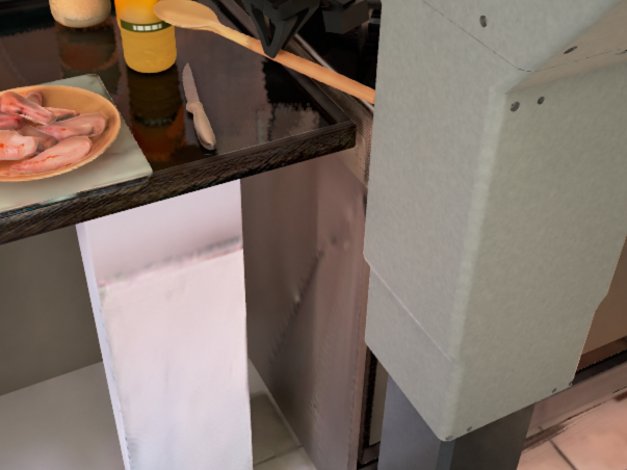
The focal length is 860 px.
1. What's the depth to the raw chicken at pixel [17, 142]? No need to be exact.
0.9 m.
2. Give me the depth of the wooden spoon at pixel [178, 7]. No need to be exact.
1.1 m.
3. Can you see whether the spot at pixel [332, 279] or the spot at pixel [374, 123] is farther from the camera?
The spot at pixel [332, 279].
